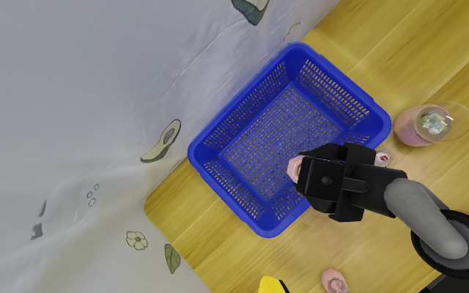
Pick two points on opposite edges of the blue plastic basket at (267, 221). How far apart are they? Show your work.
Physical span ≈ 34.2 cm
Edges: (225, 202), (349, 77)
Span in pixels = √((349 − 225)² + (202 − 77)²) = 176 px
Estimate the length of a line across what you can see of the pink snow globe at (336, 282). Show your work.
Physical span ≈ 4.5 cm
Edges: (325, 289), (343, 278)
Span in pixels = √((343 − 325)² + (289 − 278)²) = 21 px
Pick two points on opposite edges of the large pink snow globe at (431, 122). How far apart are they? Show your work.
Physical span ≈ 7.1 cm
Edges: (429, 104), (434, 142)
Span in pixels = √((434 − 429)² + (142 − 104)²) = 38 px
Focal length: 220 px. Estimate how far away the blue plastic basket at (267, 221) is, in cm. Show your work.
Distance from the camera = focal length × physical span ÷ span in pixels = 220 × 34.2 ÷ 176 = 42.8 cm
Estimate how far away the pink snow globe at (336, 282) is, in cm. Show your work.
Distance from the camera = focal length × physical span ÷ span in pixels = 220 × 4.5 ÷ 21 = 47.1 cm
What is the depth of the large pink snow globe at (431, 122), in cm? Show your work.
Distance from the camera = focal length × physical span ÷ span in pixels = 220 × 7.1 ÷ 38 = 41.1 cm
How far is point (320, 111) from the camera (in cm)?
50.7
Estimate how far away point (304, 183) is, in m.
0.226
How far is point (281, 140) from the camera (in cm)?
52.0
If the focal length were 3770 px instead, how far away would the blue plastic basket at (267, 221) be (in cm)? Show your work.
Distance from the camera = focal length × physical span ÷ span in pixels = 3770 × 34.2 ÷ 176 = 732.6 cm
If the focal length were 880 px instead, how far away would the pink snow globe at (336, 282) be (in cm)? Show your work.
Distance from the camera = focal length × physical span ÷ span in pixels = 880 × 4.5 ÷ 21 = 188.6 cm
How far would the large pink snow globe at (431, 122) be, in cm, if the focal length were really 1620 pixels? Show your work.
Distance from the camera = focal length × physical span ÷ span in pixels = 1620 × 7.1 ÷ 38 = 302.7 cm
